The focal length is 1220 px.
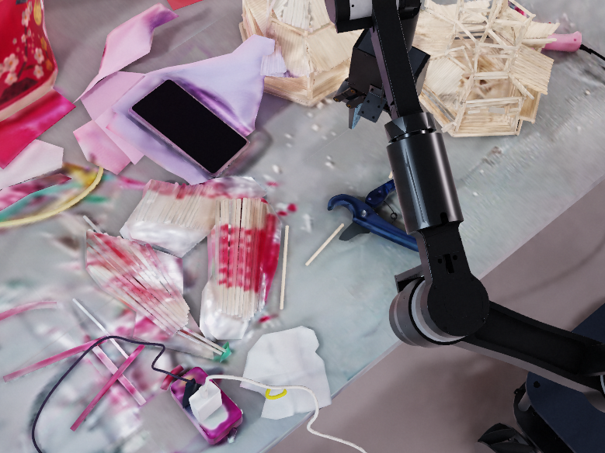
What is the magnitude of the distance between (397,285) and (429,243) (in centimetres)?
14.9

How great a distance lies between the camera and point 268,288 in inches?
69.98

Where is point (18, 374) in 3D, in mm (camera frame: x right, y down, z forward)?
(-395, 206, 1713)

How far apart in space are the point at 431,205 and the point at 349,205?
0.48m

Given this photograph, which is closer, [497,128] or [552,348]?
[552,348]

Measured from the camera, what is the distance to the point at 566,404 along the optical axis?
7.224ft

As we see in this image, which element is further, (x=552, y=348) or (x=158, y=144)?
(x=158, y=144)

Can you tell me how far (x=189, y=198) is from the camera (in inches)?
71.63

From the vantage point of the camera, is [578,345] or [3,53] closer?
[578,345]

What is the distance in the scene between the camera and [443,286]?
4.450 ft

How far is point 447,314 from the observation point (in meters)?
1.35

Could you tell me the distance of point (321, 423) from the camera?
2.46 meters

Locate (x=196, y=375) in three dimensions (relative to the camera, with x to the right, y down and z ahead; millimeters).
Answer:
(-146, 205, 1690)

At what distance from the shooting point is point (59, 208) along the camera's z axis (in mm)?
1825

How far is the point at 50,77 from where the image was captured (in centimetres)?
191.5

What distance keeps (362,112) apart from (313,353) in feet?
1.18

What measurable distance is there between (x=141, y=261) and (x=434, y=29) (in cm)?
56.6
